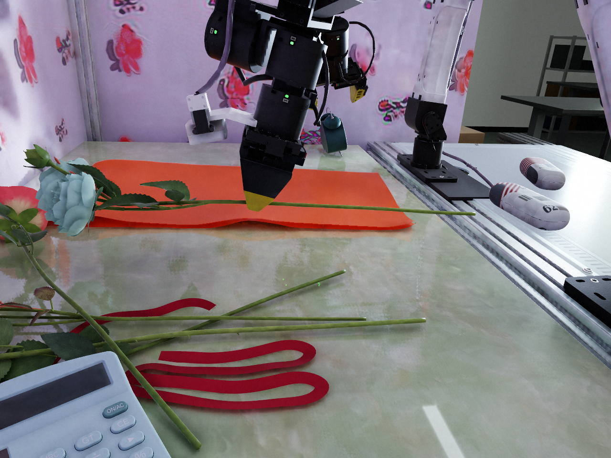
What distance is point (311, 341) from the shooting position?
1.424 feet

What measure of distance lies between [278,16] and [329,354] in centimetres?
32.8

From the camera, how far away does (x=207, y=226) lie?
67.3 centimetres

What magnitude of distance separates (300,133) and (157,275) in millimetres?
234

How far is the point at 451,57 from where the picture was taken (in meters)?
0.911

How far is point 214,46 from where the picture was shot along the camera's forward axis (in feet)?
1.625

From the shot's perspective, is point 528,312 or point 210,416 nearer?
point 210,416

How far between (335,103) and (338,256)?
29.82 inches

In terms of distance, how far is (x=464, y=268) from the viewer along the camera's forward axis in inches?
23.23

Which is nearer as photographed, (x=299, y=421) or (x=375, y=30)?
(x=299, y=421)

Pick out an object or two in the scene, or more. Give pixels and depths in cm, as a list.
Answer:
- teal twin bell alarm clock (331, 128): 107.6 cm
- artificial flower (32, 226): 60.1 cm
- printed glasses case (502, 197): 78.8 cm
- red ribbon (301, 400): 36.1 cm

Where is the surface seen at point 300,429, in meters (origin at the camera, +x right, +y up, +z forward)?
(-0.003, -0.148, 0.337)

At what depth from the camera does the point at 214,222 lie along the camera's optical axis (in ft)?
2.260

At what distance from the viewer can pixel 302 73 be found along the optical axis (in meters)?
0.477

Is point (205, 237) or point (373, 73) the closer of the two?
point (205, 237)

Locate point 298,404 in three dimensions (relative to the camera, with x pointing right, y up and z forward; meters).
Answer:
(-0.005, -0.137, 0.356)

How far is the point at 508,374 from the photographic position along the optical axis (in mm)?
404

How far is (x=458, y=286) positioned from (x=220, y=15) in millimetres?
409
